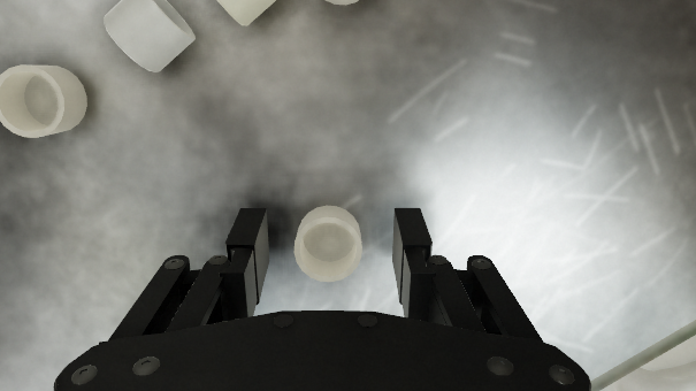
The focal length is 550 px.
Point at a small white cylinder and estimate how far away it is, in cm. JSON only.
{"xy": [339, 240], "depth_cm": 16.3}
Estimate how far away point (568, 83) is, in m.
0.156
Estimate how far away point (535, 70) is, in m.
0.155
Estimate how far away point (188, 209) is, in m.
0.163
